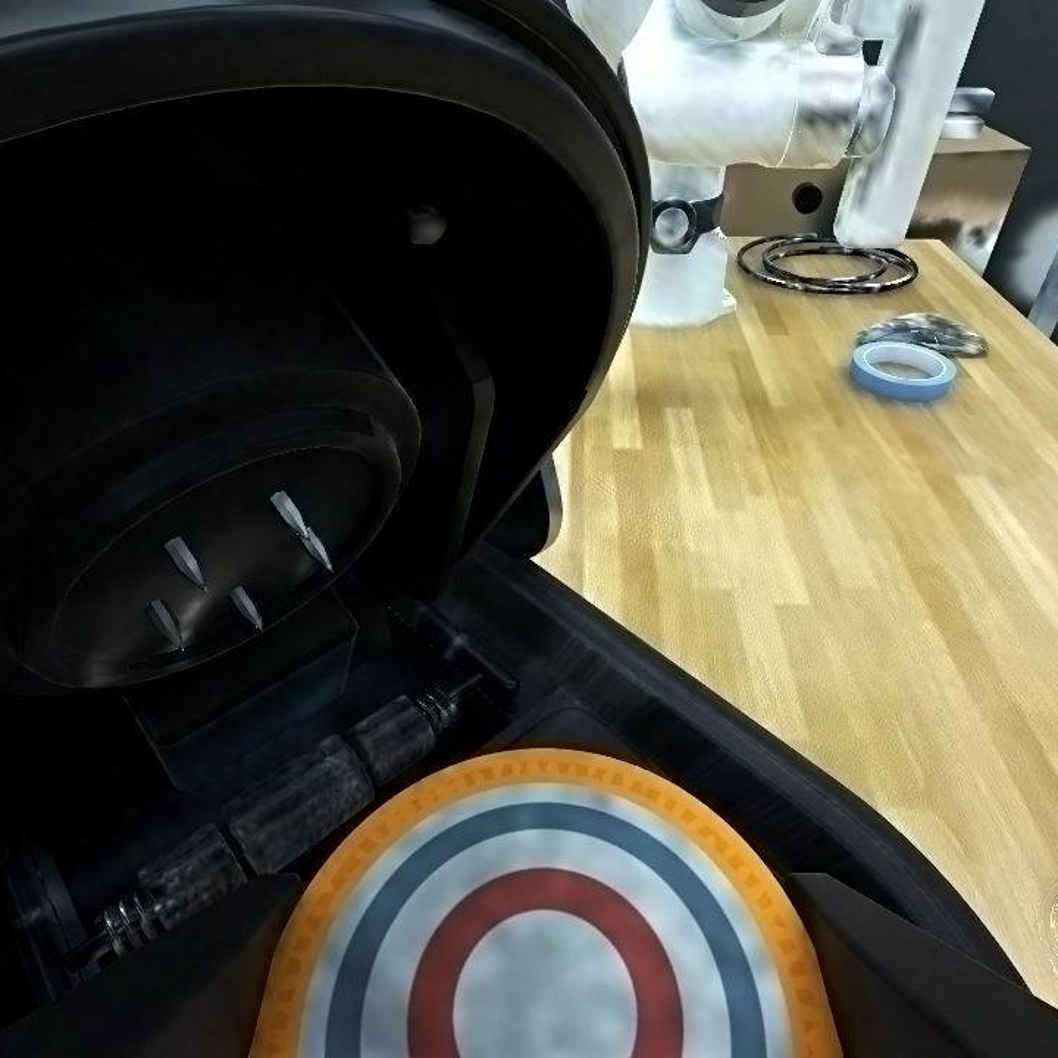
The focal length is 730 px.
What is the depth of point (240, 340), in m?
0.061
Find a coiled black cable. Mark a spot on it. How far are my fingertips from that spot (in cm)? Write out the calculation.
Where the fingertips would meet: pixel (528, 922), depth ≈ 7.7 cm
Coiled black cable: pixel (842, 287), depth ≈ 94.5 cm
Forward = object depth - fingertip depth = 94.5 - 7.7 = 86.8 cm
Right of the fingertips ≈ 40.0 cm
Down from the fingertips ≈ -35.4 cm
Distance = √(forward² + right² + down²) = √(86.8² + 40.0² + (-35.4)²) = 101.9 cm
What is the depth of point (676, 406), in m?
0.734
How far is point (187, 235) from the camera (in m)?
0.065
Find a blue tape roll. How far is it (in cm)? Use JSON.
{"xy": [883, 350], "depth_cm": 79.4}
